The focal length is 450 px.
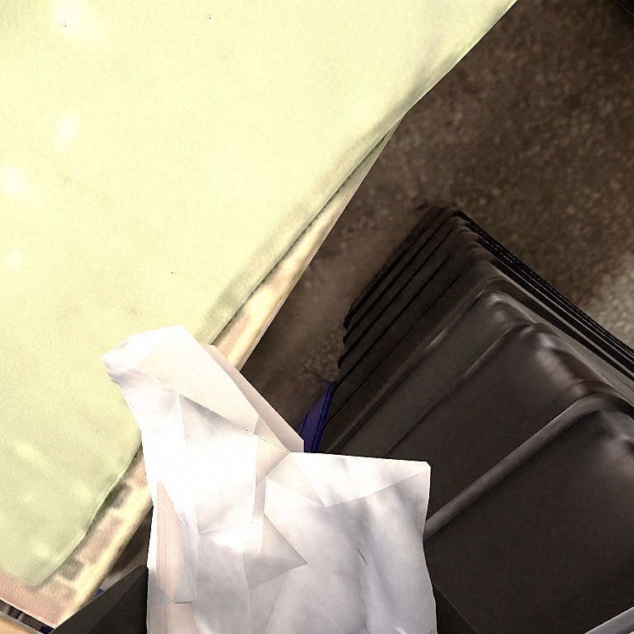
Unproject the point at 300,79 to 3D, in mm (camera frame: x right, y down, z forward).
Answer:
(-7, -103, 194)

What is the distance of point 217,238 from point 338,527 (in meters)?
0.18

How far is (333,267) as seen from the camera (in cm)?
98.0

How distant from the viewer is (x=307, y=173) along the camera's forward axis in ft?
0.69

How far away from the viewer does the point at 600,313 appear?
36.85 inches

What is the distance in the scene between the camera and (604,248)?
0.89m

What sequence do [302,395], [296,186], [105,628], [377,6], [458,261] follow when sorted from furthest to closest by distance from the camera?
[302,395]
[458,261]
[296,186]
[377,6]
[105,628]

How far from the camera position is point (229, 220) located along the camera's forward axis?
223 millimetres

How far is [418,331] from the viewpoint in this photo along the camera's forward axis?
48.6cm

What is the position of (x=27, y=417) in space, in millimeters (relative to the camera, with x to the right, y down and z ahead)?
(-189, 66, 294)

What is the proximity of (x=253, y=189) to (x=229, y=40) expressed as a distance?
6.2cm

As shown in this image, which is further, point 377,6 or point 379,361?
point 379,361

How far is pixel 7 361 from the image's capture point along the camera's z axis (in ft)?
0.91

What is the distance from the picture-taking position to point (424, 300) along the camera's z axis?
0.55 metres

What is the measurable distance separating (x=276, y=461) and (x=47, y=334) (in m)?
0.24

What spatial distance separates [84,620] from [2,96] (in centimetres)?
24.2

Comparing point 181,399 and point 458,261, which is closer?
point 181,399
